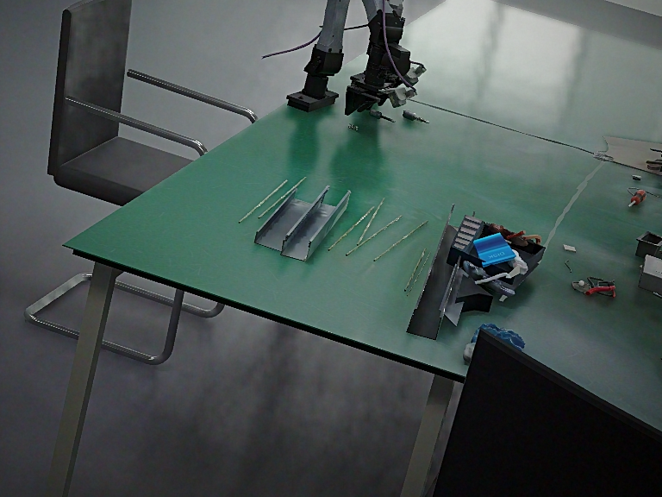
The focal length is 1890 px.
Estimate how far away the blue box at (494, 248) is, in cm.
437.1
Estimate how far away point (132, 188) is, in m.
5.18
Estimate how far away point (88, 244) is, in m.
3.88
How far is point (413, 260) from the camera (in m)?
4.30
